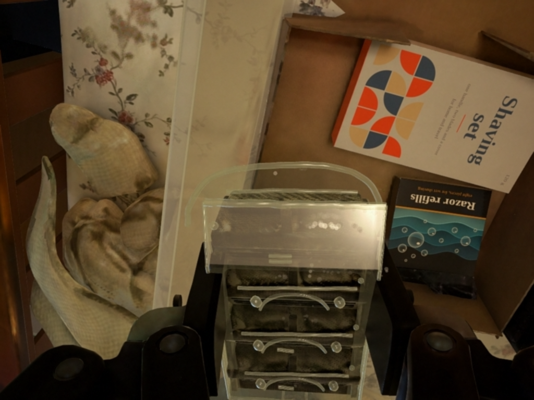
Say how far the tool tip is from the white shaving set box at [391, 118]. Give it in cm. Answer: 33.0
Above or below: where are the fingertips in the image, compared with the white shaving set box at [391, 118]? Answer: below
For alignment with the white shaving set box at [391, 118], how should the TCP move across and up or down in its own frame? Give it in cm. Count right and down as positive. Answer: (11.1, 4.3)
